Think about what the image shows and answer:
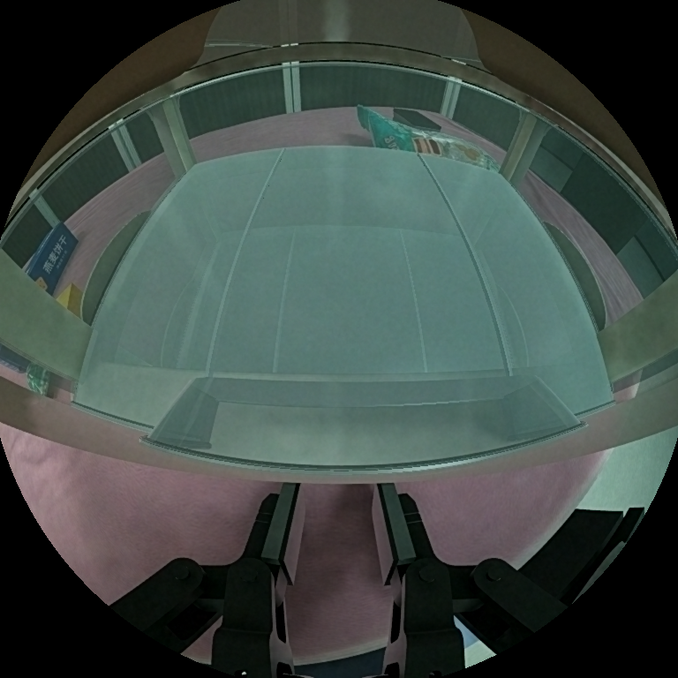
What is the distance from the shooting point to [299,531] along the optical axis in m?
0.070

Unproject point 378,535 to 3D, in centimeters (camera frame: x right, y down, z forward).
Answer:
(1.4, 7.2, 6.8)

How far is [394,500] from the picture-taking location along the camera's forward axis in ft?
0.230

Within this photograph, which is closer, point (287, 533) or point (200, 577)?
point (200, 577)

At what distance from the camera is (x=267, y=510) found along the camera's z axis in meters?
0.068

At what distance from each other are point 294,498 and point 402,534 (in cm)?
3.8

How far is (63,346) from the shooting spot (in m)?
0.042

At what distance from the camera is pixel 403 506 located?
0.232ft

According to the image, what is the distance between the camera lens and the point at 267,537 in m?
0.054

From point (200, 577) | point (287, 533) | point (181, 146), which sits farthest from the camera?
point (181, 146)

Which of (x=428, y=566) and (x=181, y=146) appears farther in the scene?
(x=181, y=146)

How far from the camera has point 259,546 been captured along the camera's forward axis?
52 mm

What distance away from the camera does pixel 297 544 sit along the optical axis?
65 millimetres

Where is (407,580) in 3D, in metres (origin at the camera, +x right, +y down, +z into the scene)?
(0.017, 0.061, 0.038)

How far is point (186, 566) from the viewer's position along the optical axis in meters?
0.035

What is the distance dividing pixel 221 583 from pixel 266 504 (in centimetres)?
3.6

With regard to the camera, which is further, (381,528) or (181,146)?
(181,146)

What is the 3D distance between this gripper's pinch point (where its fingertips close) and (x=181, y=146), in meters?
0.195

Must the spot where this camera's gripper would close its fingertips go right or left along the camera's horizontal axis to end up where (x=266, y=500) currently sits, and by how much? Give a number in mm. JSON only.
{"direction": "left", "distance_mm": 27}

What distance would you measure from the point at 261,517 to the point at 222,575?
2.7cm

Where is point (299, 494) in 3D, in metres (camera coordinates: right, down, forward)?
(-0.015, 0.058, 0.077)

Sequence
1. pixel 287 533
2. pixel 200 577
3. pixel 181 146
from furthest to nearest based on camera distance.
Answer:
pixel 181 146, pixel 287 533, pixel 200 577

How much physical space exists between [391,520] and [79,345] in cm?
12.0

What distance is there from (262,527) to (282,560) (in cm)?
1.7

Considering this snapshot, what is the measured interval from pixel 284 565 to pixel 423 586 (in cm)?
3.8

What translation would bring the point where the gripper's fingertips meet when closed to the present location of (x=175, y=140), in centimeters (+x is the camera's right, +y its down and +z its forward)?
(-8.9, -17.4, 0.1)
